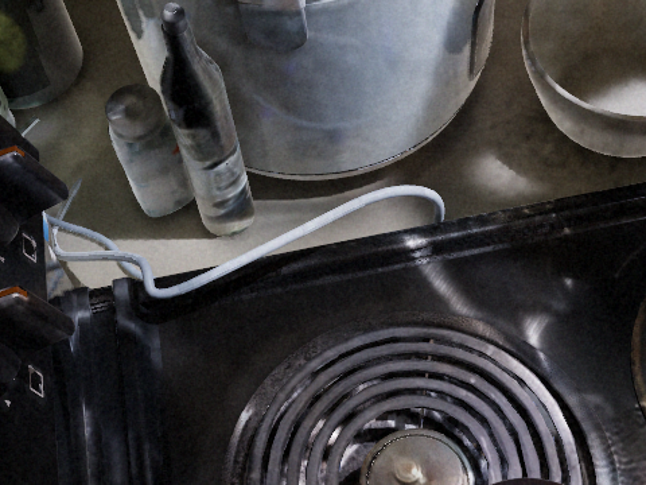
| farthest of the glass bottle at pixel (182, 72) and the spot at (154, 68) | the spot at (154, 68) |
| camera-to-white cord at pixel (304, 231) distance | 68.9 cm |
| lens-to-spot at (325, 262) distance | 72.4 cm |
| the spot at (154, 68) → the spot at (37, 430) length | 32.4 cm |
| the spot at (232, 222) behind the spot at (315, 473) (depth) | 13.8 cm |
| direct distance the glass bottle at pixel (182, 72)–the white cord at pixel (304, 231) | 12.0 cm |
